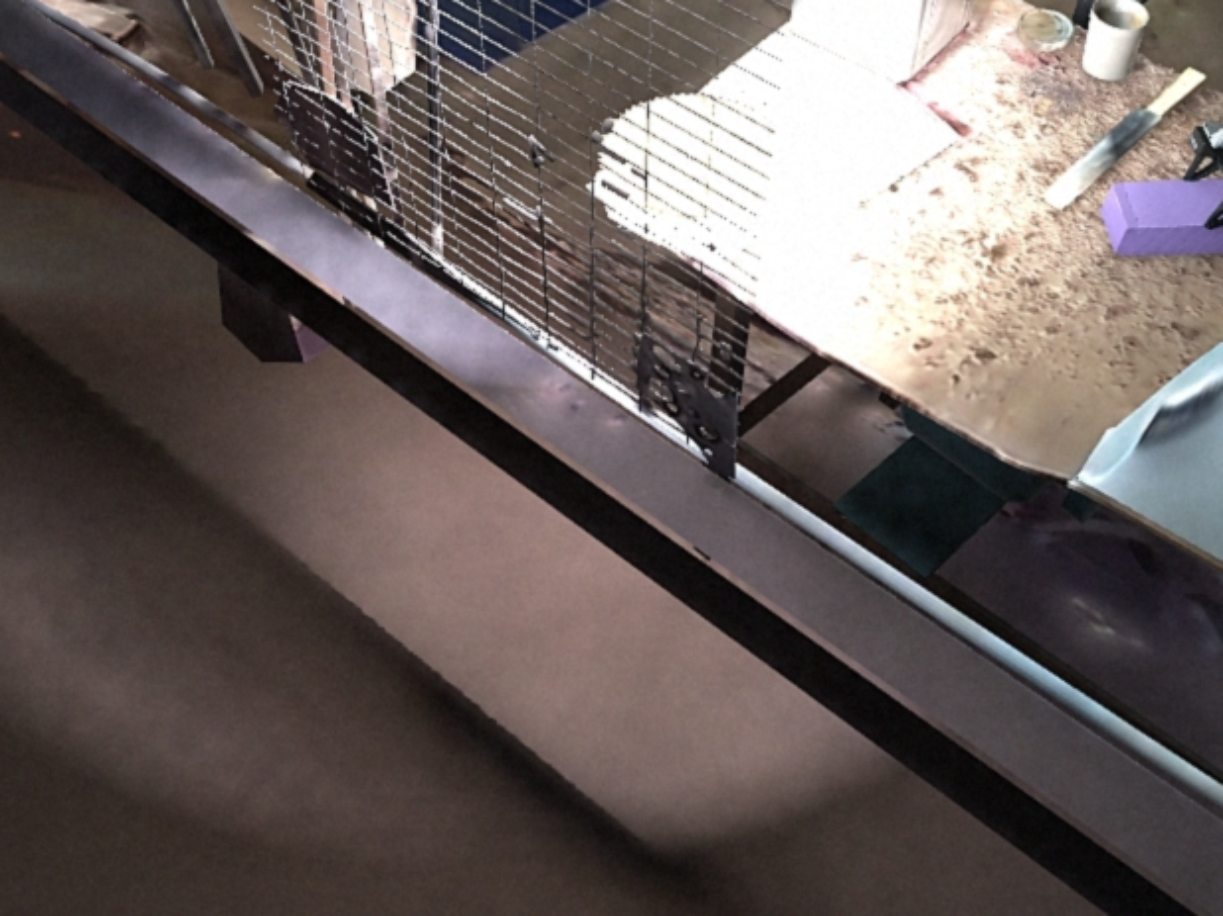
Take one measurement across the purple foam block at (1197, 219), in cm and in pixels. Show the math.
Physical size ~ 10.9 cm
Edge pixels: (1196, 182), (1198, 252)
Apparent size = sqrt((1198 - 1196)**2 + (252 - 182)**2) = 70 px
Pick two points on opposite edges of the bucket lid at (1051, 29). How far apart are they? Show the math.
Physical size ~ 10.4 cm
Edge pixels: (1015, 29), (1074, 29)
Apparent size = 1074 - 1015 = 59 px
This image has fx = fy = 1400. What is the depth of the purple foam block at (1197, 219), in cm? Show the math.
Depth = focal length * physical size / apparent size = 1400 * 10.9 / 70 = 218.0 cm
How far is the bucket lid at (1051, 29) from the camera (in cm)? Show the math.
Depth = focal length * physical size / apparent size = 1400 * 10.4 / 59 = 246.8 cm
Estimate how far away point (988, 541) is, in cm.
291.6
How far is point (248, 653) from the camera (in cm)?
266.2
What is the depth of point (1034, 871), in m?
2.455
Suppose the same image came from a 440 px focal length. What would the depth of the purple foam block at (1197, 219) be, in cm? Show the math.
Depth = focal length * physical size / apparent size = 440 * 10.9 / 70 = 68.5 cm
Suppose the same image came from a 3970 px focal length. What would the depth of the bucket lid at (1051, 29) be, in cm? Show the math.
Depth = focal length * physical size / apparent size = 3970 * 10.4 / 59 = 699.8 cm
